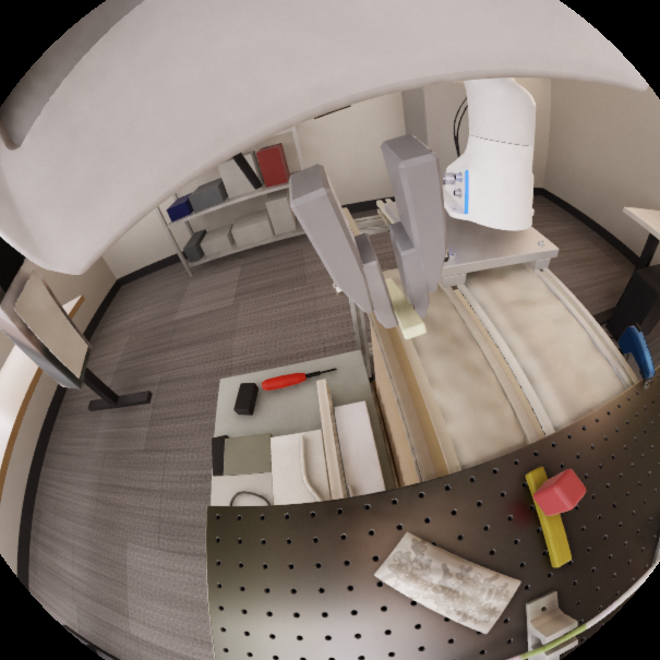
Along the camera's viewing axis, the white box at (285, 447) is 560 millimetres out.
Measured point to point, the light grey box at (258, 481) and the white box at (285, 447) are 98 millimetres apart.
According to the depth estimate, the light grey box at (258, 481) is 514 millimetres from the camera.
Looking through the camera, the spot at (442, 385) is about 300 millimetres away.
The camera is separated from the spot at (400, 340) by 354 millimetres.
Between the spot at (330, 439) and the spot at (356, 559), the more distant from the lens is the spot at (330, 439).
